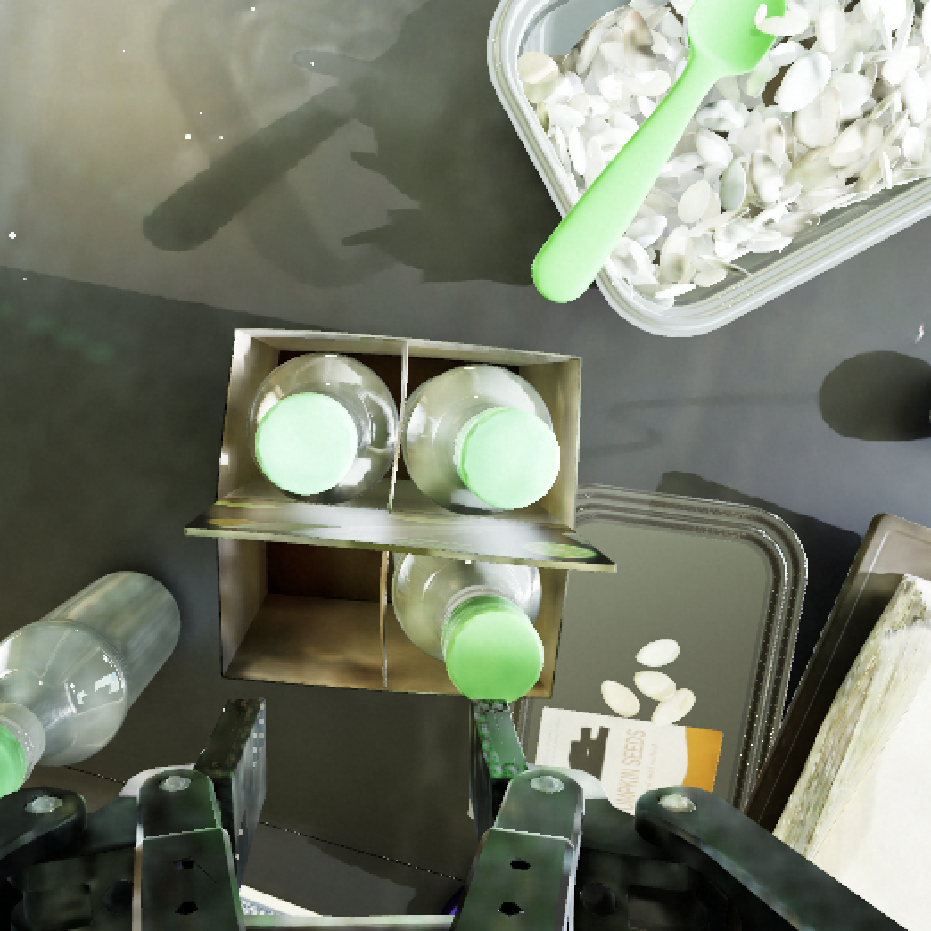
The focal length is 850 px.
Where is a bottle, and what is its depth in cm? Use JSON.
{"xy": [61, 678], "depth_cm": 27.4}
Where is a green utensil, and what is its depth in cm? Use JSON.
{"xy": [721, 6], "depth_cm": 32.2}
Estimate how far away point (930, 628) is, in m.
0.308
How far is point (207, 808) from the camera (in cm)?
12.4
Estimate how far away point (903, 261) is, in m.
0.373
